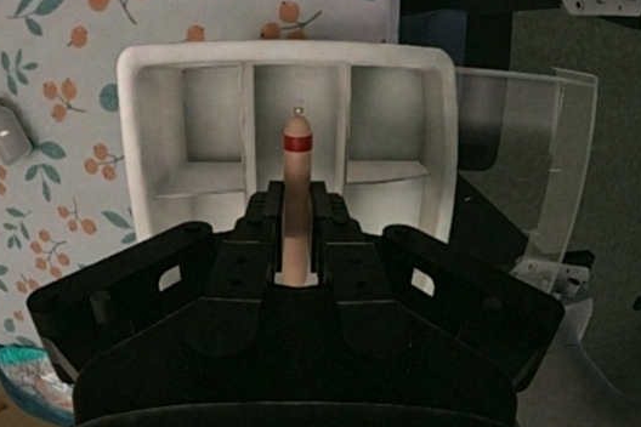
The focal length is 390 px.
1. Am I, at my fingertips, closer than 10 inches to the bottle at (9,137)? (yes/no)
No.
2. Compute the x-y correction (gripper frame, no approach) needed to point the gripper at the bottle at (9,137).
Left by 13.5 inches, down by 0.9 inches.
